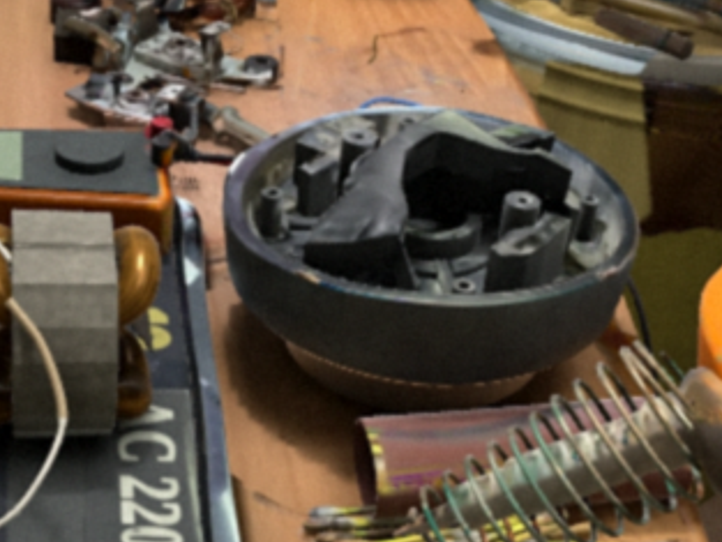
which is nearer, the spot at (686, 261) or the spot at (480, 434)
That's the spot at (480, 434).
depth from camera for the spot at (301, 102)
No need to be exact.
It's 74cm away.
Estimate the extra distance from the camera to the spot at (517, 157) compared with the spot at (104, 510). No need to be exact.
By about 9cm.
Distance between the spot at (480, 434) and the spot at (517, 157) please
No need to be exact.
10cm
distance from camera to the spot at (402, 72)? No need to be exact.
Looks like 78cm.
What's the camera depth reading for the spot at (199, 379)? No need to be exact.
Depth: 51cm.
